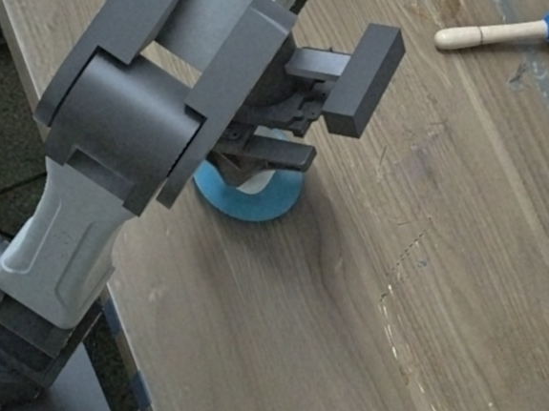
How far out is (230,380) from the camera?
1241 mm

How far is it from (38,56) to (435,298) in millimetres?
386

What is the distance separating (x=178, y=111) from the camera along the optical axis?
2.781 ft

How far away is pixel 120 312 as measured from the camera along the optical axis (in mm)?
1236

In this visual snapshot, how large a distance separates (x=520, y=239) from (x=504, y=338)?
9.8 cm

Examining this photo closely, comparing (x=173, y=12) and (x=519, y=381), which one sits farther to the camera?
(x=519, y=381)

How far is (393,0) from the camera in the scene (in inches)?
57.29

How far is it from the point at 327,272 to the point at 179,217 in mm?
131

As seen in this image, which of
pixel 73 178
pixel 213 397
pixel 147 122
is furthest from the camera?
pixel 213 397

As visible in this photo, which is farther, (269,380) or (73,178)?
(269,380)

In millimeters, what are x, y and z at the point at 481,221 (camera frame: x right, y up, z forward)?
(181, -14, 1382)

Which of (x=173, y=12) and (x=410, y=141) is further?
(x=410, y=141)

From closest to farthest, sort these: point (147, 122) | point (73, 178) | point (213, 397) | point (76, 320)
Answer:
point (147, 122) → point (73, 178) → point (76, 320) → point (213, 397)

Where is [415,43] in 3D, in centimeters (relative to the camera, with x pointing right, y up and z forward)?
(12.9, 14.8, 144.2)

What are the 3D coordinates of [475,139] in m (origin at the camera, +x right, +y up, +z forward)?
(0.180, 0.059, 1.418)

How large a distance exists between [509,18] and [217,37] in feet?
2.18

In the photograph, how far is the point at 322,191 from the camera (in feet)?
4.40

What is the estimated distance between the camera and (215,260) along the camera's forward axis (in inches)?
50.44

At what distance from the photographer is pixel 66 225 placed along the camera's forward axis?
943 mm

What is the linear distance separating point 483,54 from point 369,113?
0.35 metres

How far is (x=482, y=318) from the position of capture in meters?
1.34

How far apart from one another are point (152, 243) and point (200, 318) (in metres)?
0.07

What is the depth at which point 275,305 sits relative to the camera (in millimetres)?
1282
